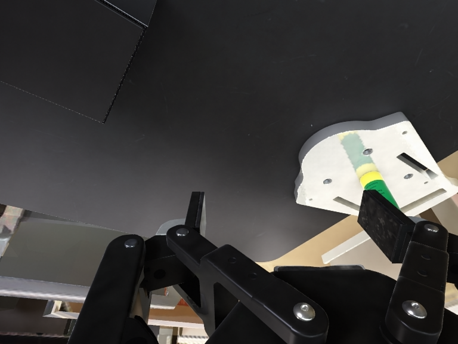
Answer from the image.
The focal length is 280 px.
The side offset from the fingertips to point <80, 74> works out to 14.2 cm left.
Point <78, 82> lies to the gripper's left.
Measured from the fingertips in the gripper frame, point <296, 108> lies 5.4 cm right, 2.1 cm up and 18.6 cm forward.
According to the wrist camera, point <78, 82> sits relative to the claw's center line at 5.9 cm up.
In the end effector frame, the vertical misalignment between the approach axis and point <80, 74> is 6.5 cm up.
